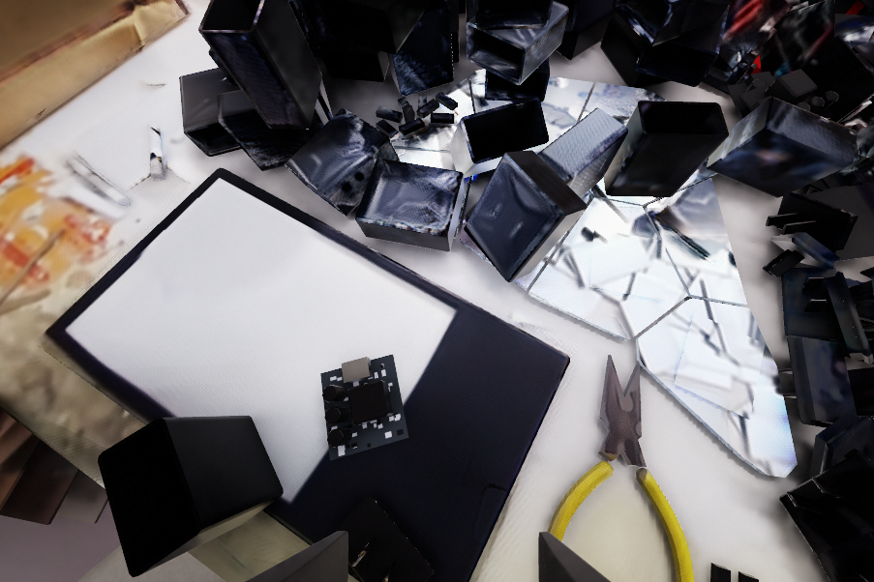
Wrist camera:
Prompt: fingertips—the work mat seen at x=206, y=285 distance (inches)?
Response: 7.6 inches

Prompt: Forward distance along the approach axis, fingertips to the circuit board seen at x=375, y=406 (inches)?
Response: 2.7 inches

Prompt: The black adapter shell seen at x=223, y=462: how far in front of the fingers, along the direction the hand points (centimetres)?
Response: 4.5 centimetres

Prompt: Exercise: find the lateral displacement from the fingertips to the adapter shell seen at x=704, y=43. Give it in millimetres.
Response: right: 148 millimetres

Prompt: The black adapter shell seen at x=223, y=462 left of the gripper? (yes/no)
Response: yes

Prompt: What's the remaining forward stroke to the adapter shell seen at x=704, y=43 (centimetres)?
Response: 11.3 centimetres

